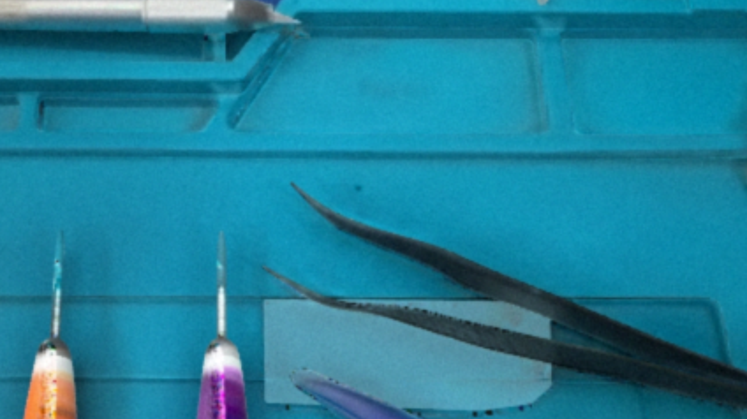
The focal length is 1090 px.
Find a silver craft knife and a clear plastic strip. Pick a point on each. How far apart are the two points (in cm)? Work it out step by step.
Silver craft knife: pixel (7, 14), depth ≈ 25.8 cm
Clear plastic strip: pixel (303, 333), depth ≈ 23.5 cm
Difference across the image ≈ 10.2 cm
Depth difference = 25.8 − 23.5 = 2.3 cm
Distance = √(difference across the image² + depth difference²) = √(10.2² + 2.3²) = 10.5 cm
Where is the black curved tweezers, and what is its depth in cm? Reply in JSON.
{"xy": [721, 377], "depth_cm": 22.7}
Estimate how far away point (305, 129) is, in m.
0.259
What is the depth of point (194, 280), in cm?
24.2
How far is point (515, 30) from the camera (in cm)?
26.7
